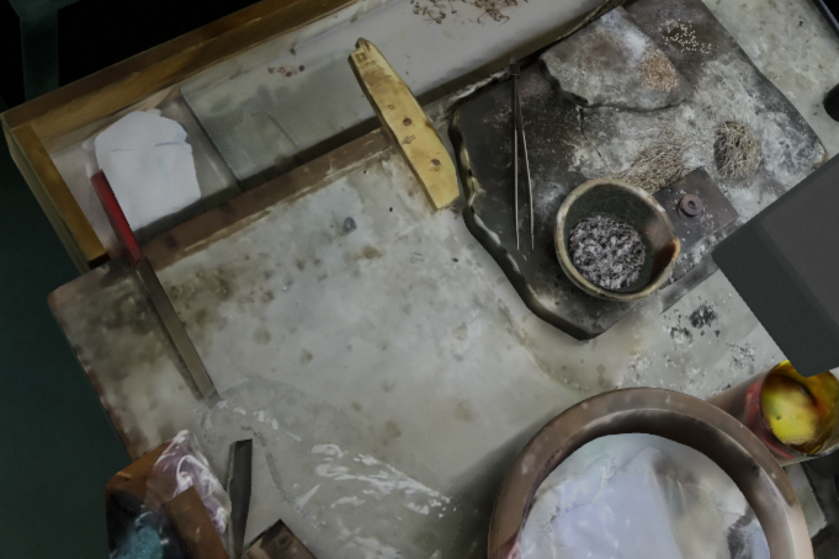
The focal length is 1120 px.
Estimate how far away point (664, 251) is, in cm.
86.7
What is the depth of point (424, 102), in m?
1.074
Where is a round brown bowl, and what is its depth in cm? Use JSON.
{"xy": [684, 546], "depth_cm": 77.5}
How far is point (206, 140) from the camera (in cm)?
100.5
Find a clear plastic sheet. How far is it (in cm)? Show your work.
Pixel: (370, 484)
Edges: (220, 398), (450, 551)
Size in pixels = √((450 - 220)² + (551 - 398)²) = 276 px
True size ≈ 19.6 cm
Distance from the camera = focal length × true size / size in pixels = 1120 × 19.6 / 276 = 79.5 cm
